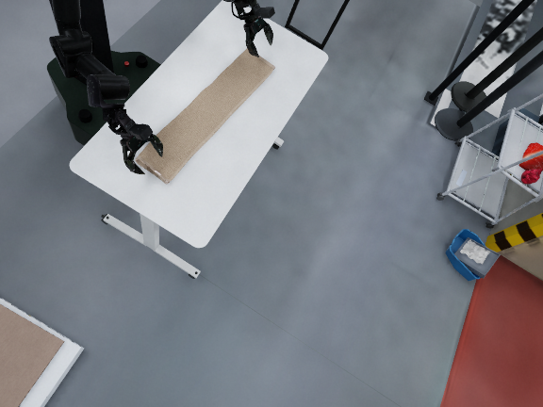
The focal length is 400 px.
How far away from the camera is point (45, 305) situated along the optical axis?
6.353 feet

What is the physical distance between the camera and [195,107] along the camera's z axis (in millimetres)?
1664

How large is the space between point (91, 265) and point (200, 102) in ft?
3.52

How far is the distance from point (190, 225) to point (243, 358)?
972 mm

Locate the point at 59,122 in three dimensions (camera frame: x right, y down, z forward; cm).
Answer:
(-127.0, -49.0, 232.4)

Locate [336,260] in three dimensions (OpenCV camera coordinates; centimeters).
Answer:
(39.1, 34.7, 244.7)

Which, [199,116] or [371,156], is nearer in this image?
[199,116]

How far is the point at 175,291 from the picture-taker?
212.9 centimetres

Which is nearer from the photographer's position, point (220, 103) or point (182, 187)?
point (182, 187)

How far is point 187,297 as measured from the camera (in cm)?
213.3

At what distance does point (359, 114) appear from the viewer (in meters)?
2.95

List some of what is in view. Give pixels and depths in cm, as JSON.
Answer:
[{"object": "rack", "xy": [487, 175], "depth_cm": 246.3}, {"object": "white rectangular block", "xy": [60, 362], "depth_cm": 178.4}, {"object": "long brown towel", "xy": [249, 71], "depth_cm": 181.6}, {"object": "blue bin", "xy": [452, 252], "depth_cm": 258.2}]

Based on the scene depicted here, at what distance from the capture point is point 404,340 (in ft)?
7.76

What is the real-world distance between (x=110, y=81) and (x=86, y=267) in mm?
1184

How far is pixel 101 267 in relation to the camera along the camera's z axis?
81.70 inches

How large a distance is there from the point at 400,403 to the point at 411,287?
26.15 inches

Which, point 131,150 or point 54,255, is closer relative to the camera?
point 131,150

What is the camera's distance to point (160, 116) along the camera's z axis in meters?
1.62
